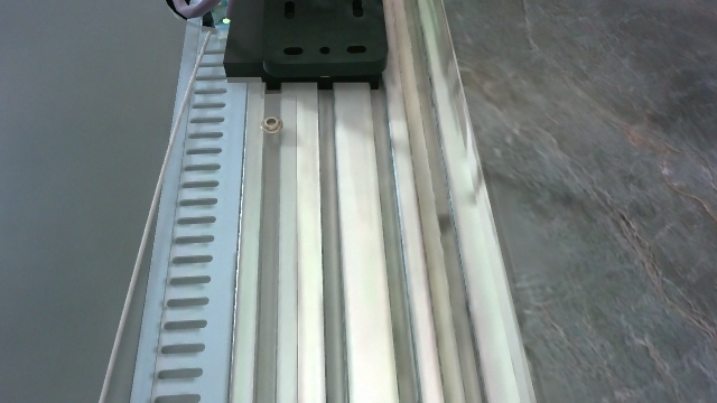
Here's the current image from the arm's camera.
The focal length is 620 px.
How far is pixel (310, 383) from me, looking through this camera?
25.8 cm
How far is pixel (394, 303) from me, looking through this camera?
28.9 cm
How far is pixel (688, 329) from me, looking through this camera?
26.9 cm
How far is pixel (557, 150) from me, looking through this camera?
32.7 cm
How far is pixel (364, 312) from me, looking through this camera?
27.6 cm
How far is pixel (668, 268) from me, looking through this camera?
28.7 cm
